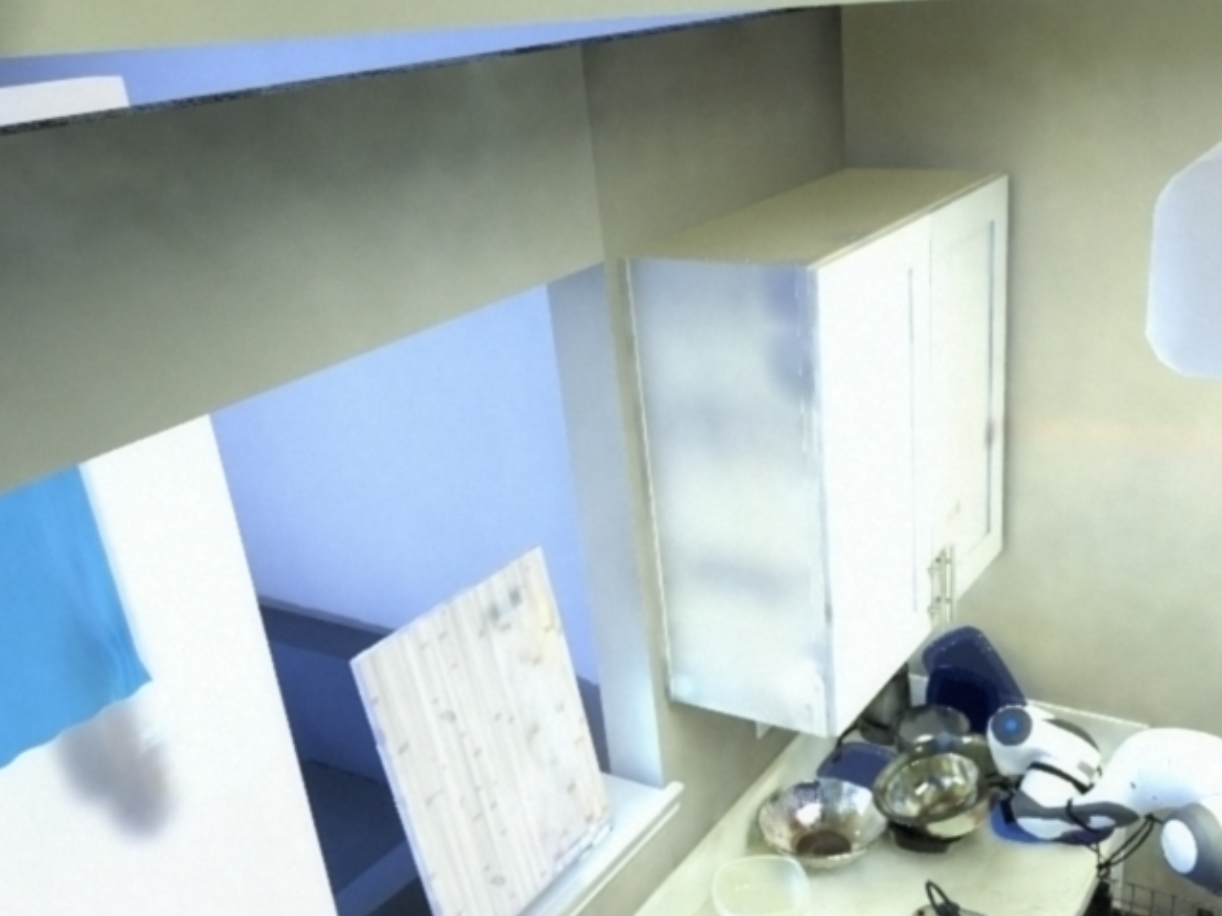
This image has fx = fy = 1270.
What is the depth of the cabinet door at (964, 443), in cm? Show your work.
True span ≈ 76.0 cm
Edge pixels: (964, 191), (964, 592)
Span in pixels = 592 − 191 = 401 px
Distance = focal length × true span ÷ span in pixels = 1270 × 76.0 ÷ 401 = 240.7 cm
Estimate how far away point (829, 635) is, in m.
1.98
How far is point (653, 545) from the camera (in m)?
2.08
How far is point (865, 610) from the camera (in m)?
2.09
